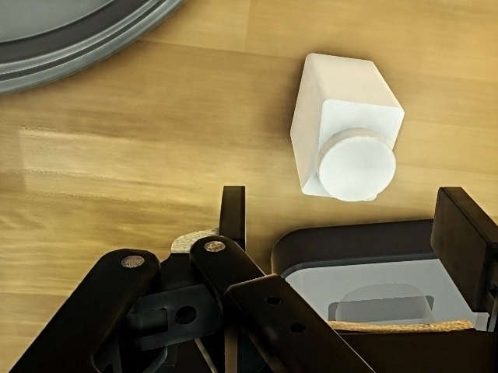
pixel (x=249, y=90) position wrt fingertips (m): left by 0.030, up by 0.017, forward by 0.100
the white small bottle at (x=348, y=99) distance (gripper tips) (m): 0.054
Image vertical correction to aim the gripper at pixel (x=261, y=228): down
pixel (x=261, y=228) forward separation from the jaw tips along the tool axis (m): 0.117
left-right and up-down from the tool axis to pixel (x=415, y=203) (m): right by 0.066, down by 0.052
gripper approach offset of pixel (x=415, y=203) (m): 0.117
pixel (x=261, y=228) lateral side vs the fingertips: left
